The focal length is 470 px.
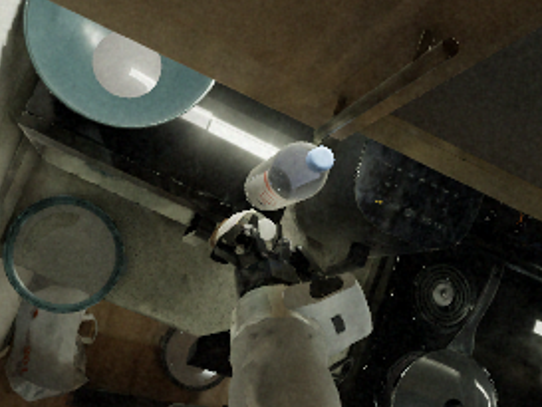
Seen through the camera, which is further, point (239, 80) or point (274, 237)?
point (274, 237)

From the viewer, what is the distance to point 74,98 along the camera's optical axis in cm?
72.5

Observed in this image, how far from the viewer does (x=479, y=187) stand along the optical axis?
61.3cm

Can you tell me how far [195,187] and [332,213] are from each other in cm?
30.9

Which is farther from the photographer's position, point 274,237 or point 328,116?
point 274,237

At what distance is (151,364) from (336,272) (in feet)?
3.526

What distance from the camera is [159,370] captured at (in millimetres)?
1823

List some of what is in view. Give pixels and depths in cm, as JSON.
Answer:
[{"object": "white plastic bag", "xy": [58, 348], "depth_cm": 143.8}, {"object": "clear water bottle", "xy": [286, 187], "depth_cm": 67.2}, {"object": "round plate", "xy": [90, 269], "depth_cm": 100.1}]

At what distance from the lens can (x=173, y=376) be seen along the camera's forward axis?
1834 mm

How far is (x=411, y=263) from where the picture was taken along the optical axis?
47.05 inches

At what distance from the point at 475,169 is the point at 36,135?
2.133 feet

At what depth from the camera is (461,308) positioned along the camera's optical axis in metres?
1.207

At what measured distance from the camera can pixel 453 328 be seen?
1.202 metres

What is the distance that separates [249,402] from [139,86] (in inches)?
24.59

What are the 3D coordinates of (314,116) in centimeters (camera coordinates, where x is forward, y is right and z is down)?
(53.5, 4.0, -9.1)

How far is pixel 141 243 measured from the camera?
1047 mm

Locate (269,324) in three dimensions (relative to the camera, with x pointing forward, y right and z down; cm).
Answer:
(39.6, -0.5, 10.4)
